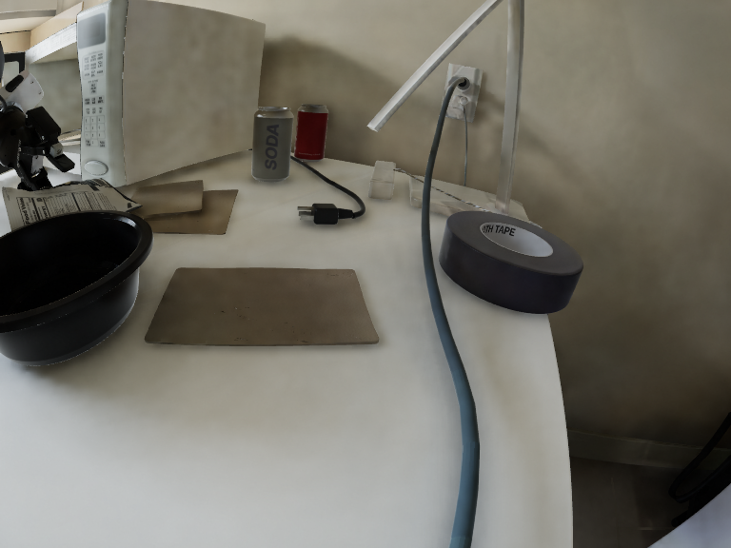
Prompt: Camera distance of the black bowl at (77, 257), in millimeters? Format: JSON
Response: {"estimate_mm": 260}

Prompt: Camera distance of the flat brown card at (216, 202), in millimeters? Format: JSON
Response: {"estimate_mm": 445}

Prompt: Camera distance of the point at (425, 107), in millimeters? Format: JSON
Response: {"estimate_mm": 677}

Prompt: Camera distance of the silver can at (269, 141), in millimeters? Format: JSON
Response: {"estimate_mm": 517}

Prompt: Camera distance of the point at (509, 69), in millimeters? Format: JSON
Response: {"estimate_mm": 421}

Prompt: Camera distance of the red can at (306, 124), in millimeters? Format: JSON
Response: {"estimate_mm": 675}

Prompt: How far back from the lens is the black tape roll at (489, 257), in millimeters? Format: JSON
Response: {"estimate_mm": 298}

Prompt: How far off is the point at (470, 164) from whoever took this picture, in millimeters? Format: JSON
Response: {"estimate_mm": 702}

